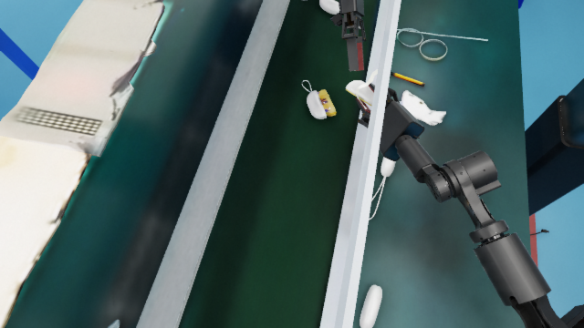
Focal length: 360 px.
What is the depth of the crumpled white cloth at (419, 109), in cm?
96.3
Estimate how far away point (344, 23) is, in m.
0.866
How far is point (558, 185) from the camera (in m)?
1.037
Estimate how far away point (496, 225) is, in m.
0.574
